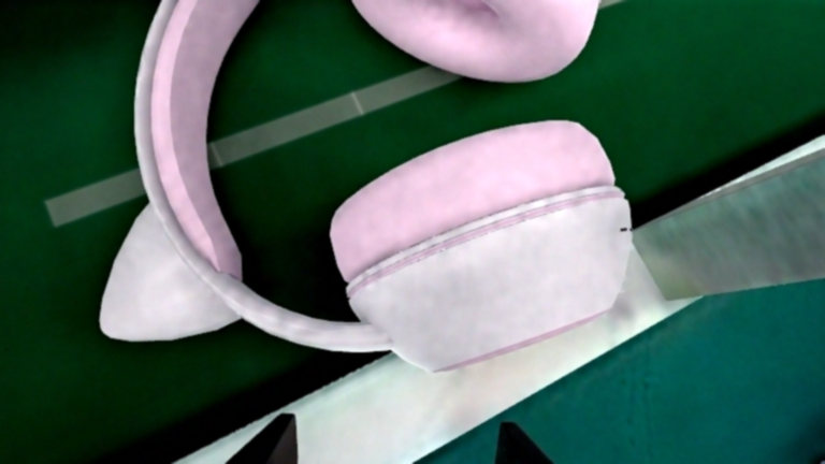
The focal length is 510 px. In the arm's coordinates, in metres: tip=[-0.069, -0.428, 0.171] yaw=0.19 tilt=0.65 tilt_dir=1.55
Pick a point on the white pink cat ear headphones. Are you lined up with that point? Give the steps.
White pink cat ear headphones: pixel (488, 240)
Spot straight below the gripper: (359, 399)
Error right in the picture ≈ 0.026 m
Error up in the picture ≈ 0.048 m
Picture right, in the arm's axes = (cos(yaw), sin(yaw)) = (cos(0.19), sin(0.19)) = (0.982, 0.189)
Picture up, in the arm's axes = (-sin(yaw), cos(yaw)) = (-0.189, 0.982)
Move = error right · picture right + error up · picture up = 0.026 · (0.982, 0.189) + 0.048 · (-0.189, 0.982) = (0.016, 0.052) m
New position = tip + move = (-0.069, -0.428) + (0.016, 0.052) = (-0.053, -0.376) m
Length of the move = √(0.016² + 0.052²) = 0.054 m
Lined up (within 0.02 m)? 0.054 ≥ 0.02, so no
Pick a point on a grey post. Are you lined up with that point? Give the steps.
Grey post: pixel (771, 211)
Spot straight below the gripper: (359, 399)
Error right in the picture ≈ 0.123 m
Error up in the picture ≈ 0.066 m
Picture right, in the arm's axes = (cos(yaw), sin(yaw)) = (cos(0.19), sin(0.19)) = (0.982, 0.189)
Picture up, in the arm's axes = (-sin(yaw), cos(yaw)) = (-0.189, 0.982)
Move = error right · picture right + error up · picture up = 0.123 · (0.982, 0.189) + 0.066 · (-0.189, 0.982) = (0.108, 0.088) m
New position = tip + move = (-0.069, -0.428) + (0.108, 0.088) = (0.039, -0.340) m
Length of the move = √(0.108² + 0.088²) = 0.139 m
Lined up (within 0.02 m)? 0.139 ≥ 0.02, so no
